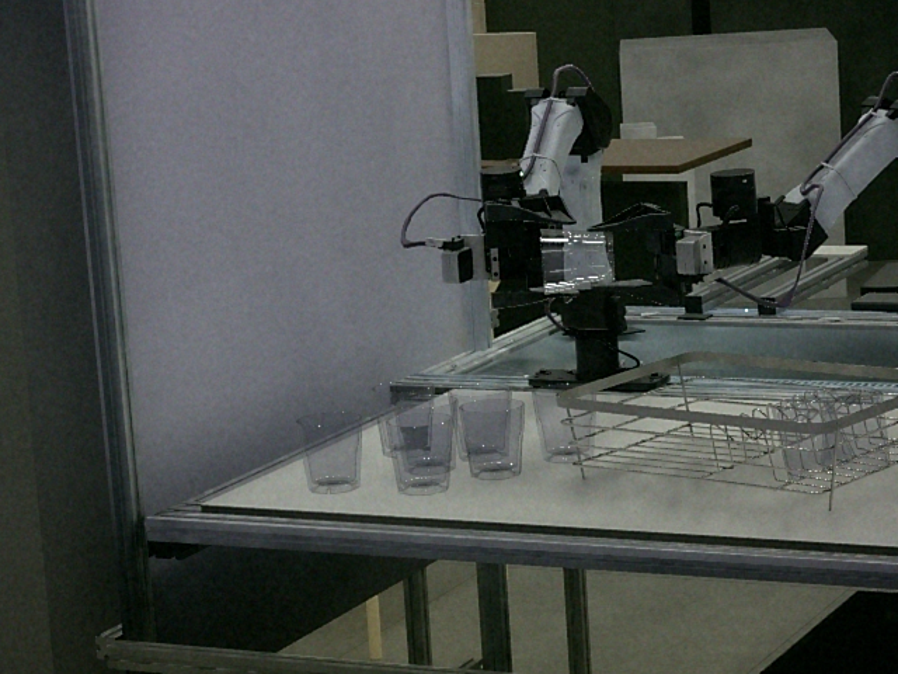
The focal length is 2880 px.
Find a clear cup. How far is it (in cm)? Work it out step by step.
Position in the image: (582, 268)
Edge pixels: (541, 262), (612, 257)
Size in pixels = sqrt((612 - 541)^2 + (262 - 257)^2) = 71 px
True size ≈ 9.0 cm
Distance from the camera = focal length * true size / size in pixels = 2880 * 9.0 / 71 = 365.1 cm
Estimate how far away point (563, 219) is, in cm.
364.7
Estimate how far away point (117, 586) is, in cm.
381.6
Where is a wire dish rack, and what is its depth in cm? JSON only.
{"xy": [764, 424], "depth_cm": 334.9}
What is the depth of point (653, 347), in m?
4.471
